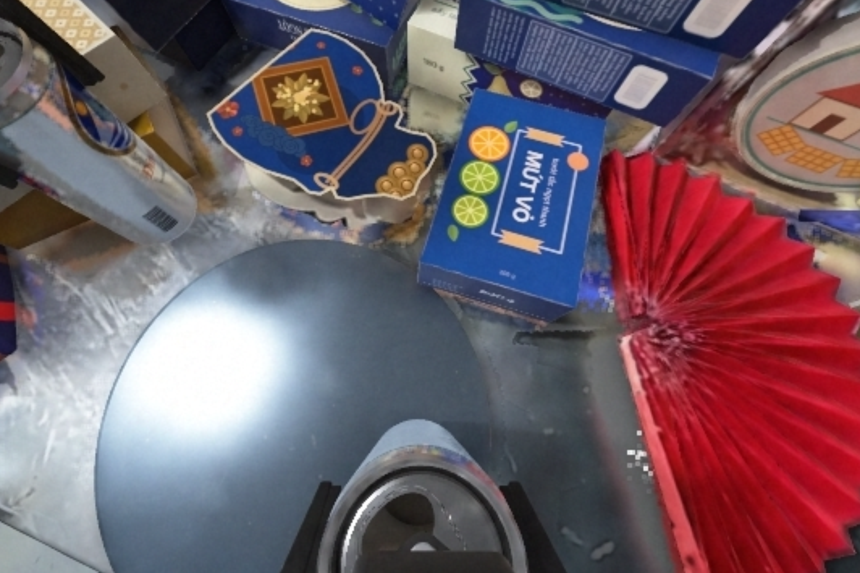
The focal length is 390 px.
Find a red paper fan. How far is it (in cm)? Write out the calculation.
Position in the image: (720, 282)
Endpoints: (635, 400), (856, 336)
Size in pixels = sqrt((856 - 635)^2 + (400 - 336)^2) = 230 px
Real size: about 15.7 cm
Depth = focal length * real size / size in pixels = 390 * 15.7 / 230 = 26.6 cm
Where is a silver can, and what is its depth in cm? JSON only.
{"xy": [68, 144], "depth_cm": 17.4}
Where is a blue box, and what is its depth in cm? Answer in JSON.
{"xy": [666, 81], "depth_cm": 22.6}
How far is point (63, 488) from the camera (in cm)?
24.0
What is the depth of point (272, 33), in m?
0.34
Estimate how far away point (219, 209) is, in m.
0.30
